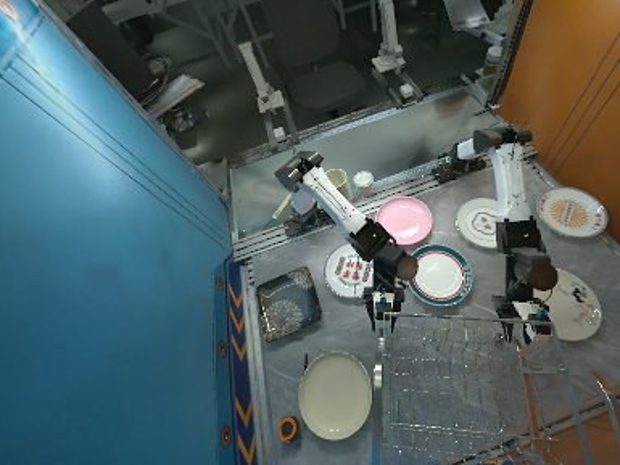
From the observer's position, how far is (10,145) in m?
0.486

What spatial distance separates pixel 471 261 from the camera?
0.837 m

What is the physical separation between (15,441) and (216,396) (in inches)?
16.46

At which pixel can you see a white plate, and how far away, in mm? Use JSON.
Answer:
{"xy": [435, 282], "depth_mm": 837}

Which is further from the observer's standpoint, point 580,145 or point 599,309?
point 580,145

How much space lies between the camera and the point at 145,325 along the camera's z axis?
62.6 cm

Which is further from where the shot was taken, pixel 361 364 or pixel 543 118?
pixel 543 118

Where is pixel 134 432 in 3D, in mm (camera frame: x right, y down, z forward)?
(-270, 317, 537)

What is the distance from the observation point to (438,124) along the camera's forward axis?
3.715ft

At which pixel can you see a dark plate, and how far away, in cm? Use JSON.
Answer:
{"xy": [277, 312], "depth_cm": 95.1}

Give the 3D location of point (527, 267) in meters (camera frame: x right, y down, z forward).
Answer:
(0.451, 0.070, 0.513)

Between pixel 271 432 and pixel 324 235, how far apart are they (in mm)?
587

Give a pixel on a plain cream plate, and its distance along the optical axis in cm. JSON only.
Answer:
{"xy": [324, 398], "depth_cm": 80.4}

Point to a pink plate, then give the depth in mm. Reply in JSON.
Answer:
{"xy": [395, 219], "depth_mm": 978}

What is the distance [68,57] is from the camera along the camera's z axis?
0.661m

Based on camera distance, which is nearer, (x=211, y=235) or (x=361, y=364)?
(x=361, y=364)

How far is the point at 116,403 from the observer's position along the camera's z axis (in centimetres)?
52.3

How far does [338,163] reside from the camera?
1.192m

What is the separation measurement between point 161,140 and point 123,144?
0.204m

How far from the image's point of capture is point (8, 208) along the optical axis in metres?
0.459

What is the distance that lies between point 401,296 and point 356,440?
390 mm
